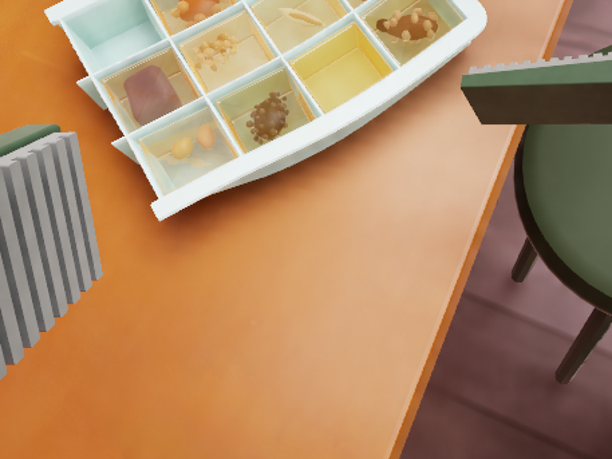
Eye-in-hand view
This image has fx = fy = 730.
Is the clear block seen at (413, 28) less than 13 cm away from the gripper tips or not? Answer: no
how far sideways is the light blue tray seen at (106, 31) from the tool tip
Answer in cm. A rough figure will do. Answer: 12 cm left
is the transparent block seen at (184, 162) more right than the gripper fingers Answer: no
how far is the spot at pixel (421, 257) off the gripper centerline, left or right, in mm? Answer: 12 mm right
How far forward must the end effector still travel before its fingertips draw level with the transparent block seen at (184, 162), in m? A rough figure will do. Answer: 0.16 m
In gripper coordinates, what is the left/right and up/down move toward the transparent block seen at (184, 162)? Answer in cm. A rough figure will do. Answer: 8 cm left, 4 cm down
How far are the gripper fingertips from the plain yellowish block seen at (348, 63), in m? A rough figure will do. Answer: 0.18 m
